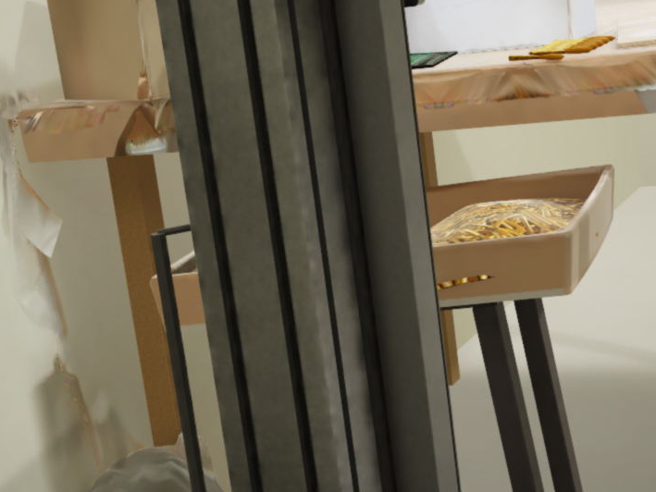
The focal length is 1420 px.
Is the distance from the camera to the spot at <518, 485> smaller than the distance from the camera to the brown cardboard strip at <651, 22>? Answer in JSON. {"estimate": true}
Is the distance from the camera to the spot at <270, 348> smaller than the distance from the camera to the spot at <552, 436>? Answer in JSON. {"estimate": true}
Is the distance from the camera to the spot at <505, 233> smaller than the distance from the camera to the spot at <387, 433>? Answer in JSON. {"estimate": false}
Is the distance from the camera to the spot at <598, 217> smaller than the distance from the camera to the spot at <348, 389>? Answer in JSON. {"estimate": false}
